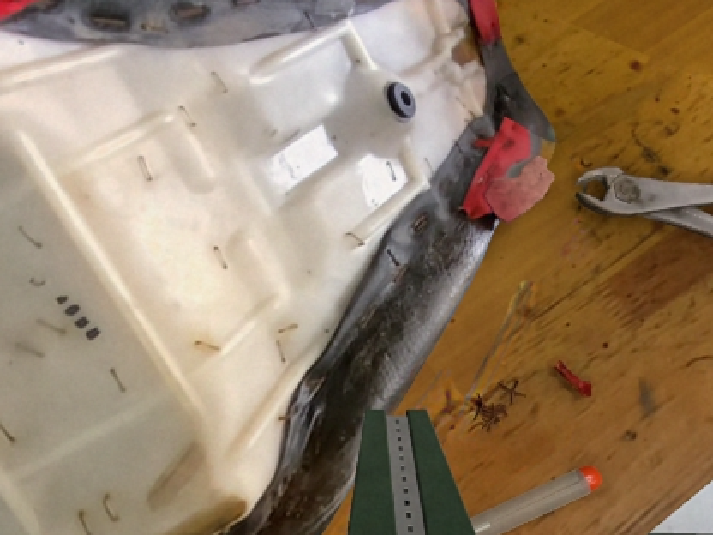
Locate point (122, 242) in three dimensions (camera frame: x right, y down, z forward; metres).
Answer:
(-0.076, -0.008, 0.244)

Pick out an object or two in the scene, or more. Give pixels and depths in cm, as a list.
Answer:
- orange-tipped tube [592, 479]: 36.5 cm
- silver pliers [659, 201]: 41.6 cm
- flat pink scrap [515, 204]: 36.5 cm

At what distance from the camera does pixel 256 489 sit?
0.843 feet

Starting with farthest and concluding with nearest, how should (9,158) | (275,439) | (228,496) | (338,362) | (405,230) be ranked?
(405,230), (338,362), (275,439), (228,496), (9,158)

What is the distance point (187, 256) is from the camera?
26.3 cm

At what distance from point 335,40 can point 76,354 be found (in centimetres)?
17.2

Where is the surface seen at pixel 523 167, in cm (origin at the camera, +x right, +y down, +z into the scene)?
(8.6, -5.1, 38.8)

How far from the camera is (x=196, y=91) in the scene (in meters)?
0.278

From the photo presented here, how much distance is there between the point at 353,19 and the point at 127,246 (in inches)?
6.18

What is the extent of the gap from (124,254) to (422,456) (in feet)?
0.448

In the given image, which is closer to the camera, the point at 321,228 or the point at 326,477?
the point at 326,477

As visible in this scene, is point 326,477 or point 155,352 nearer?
point 155,352

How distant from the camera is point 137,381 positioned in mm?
248

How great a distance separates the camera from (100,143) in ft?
0.800

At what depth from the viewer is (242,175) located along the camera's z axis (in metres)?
0.293

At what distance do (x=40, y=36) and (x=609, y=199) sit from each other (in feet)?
0.985

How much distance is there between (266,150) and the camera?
301 millimetres

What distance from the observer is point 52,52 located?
23.8 centimetres
